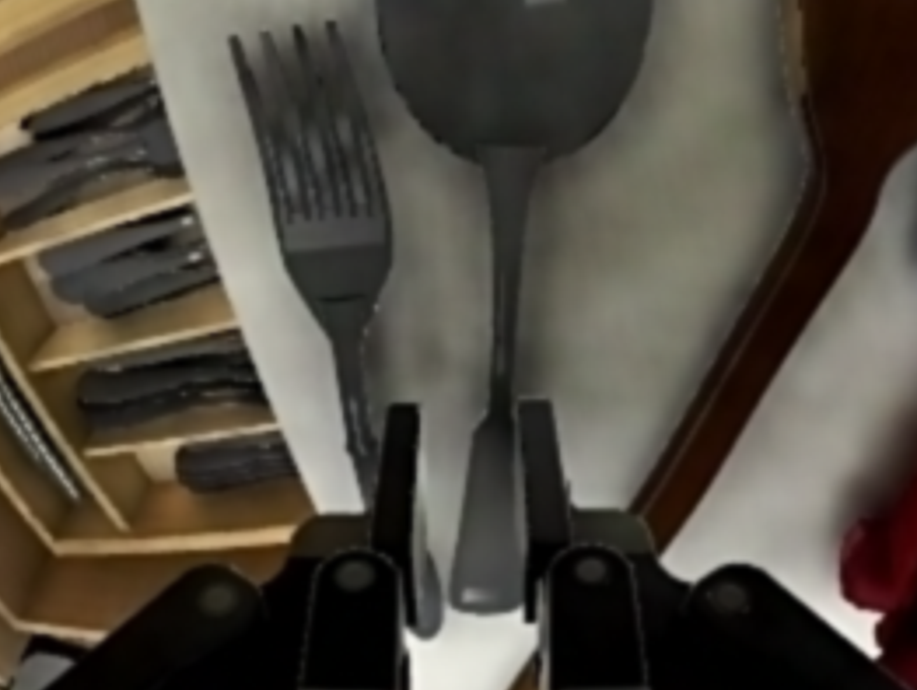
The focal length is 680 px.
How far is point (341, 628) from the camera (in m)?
0.076
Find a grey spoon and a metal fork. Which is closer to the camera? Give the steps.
Grey spoon: at (470, 43), depth: about 10.9 cm
Metal fork: at (344, 295), depth: about 12.9 cm
Depths: 10.9 < 12.9
Closer: grey spoon
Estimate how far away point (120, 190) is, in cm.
33.2
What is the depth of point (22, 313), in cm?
34.2
